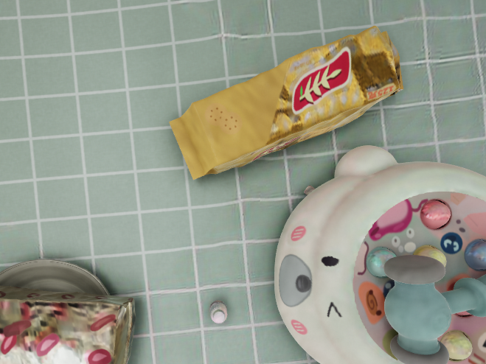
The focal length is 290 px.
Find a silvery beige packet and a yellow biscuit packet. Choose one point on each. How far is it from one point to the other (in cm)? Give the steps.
Silvery beige packet: at (14, 334), depth ≈ 22.3 cm
Yellow biscuit packet: at (321, 81), depth ≈ 22.8 cm
Offset in the image plane ≈ 31.5 cm
Depth offset = 22.8 - 22.3 = 0.5 cm
Total distance = sqrt(offset in the image plane^2 + depth offset^2) = sqrt(31.5^2 + 0.5^2) = 31.5 cm
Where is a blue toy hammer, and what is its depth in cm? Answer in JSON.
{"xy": [423, 319], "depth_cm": 18.0}
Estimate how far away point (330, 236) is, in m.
0.227
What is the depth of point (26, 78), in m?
0.269
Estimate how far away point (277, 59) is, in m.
0.269
